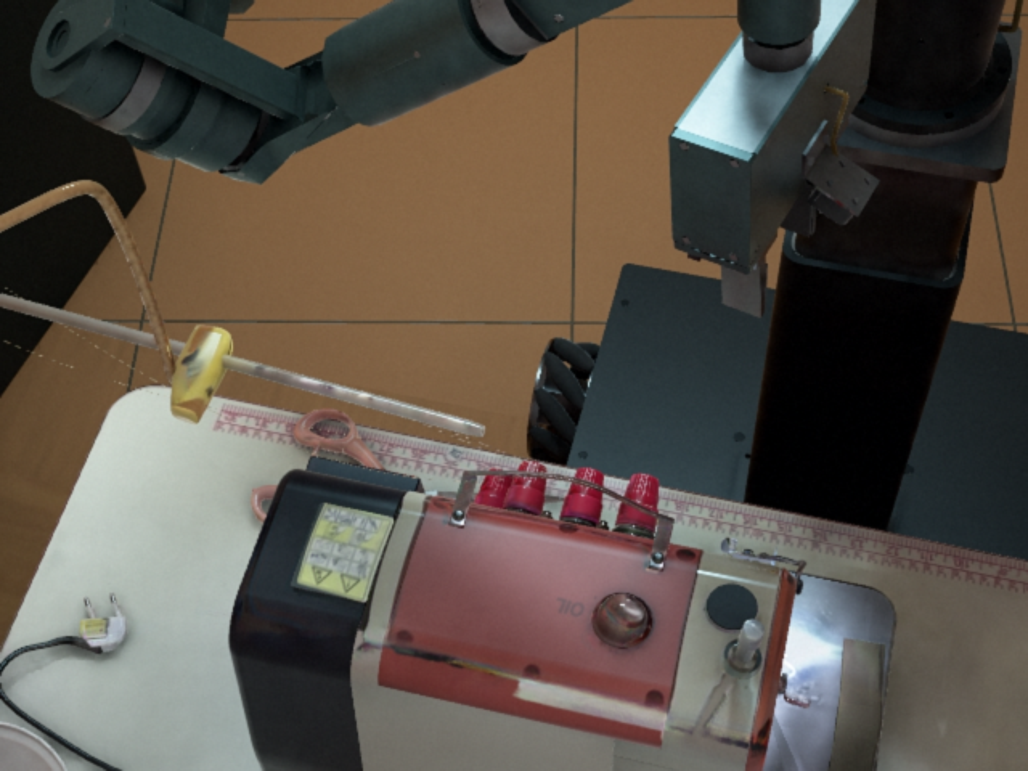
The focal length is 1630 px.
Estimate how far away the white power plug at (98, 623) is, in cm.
114.4
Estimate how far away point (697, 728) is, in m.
0.851
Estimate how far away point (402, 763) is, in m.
0.944
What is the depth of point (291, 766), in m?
0.990
